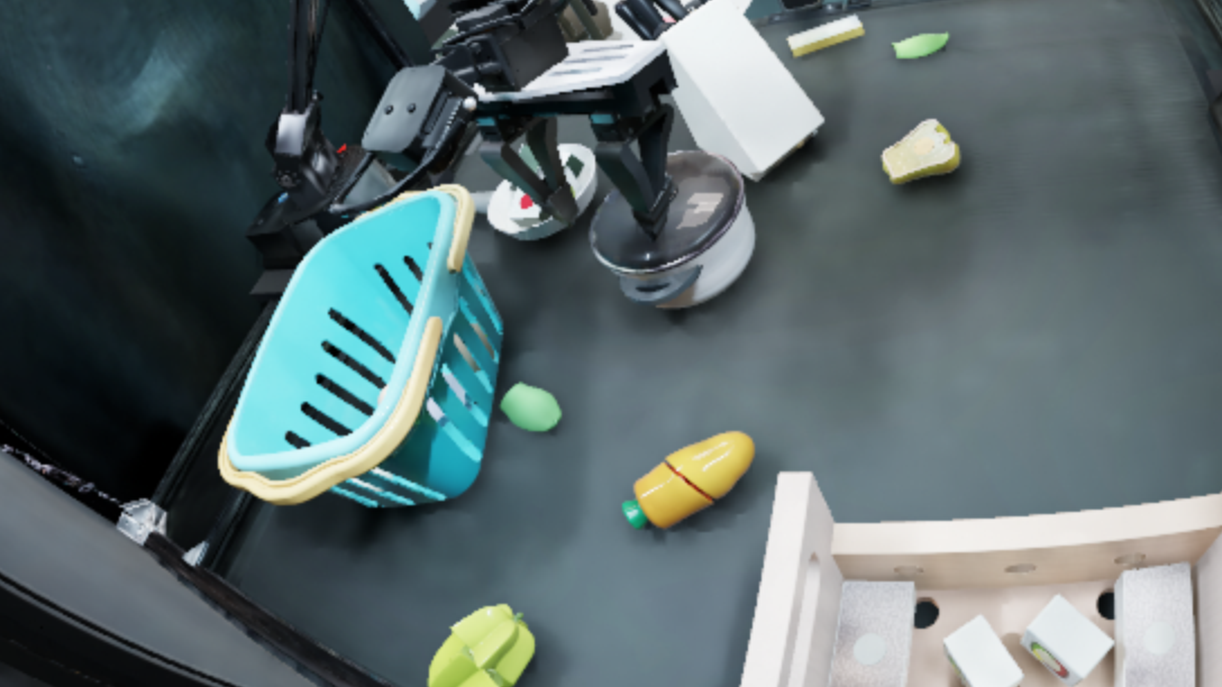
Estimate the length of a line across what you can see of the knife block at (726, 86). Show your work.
Actual size ≈ 14.0 cm
Endpoints: (676, 22), (783, 160)
Apparent size = √((783 - 676)² + (160 - 22)²) = 175 px
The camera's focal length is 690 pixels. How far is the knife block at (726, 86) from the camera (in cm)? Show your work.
Distance from the camera = focal length · actual size / apparent size = 690 · 14.0 / 175 = 55.2 cm
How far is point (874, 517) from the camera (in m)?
0.339
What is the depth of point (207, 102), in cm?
79.3
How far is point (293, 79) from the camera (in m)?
0.628
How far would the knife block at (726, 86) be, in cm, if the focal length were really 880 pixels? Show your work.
Distance from the camera = focal length · actual size / apparent size = 880 · 14.0 / 175 = 70.4 cm
